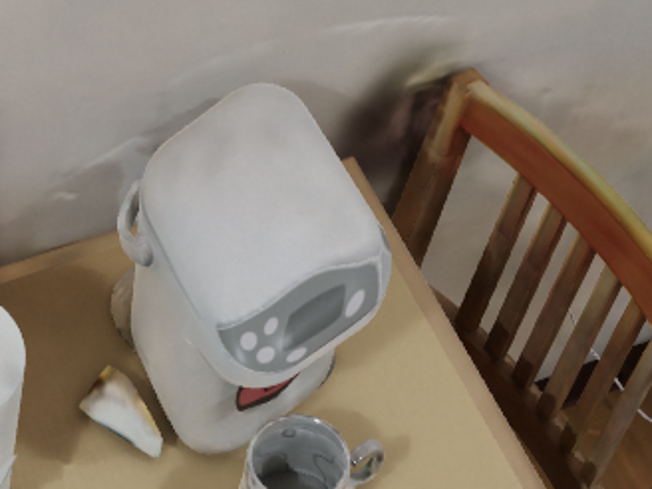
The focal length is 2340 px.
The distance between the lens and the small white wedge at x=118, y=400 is 7.3 ft.
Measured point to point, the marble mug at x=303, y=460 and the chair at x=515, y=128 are 1.4 ft apart.
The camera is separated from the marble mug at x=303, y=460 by 7.3 ft.
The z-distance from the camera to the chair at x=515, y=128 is 7.8 ft.
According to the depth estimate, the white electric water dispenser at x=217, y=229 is 6.9 ft from the camera.
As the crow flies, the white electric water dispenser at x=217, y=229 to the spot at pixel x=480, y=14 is 1.4 ft.
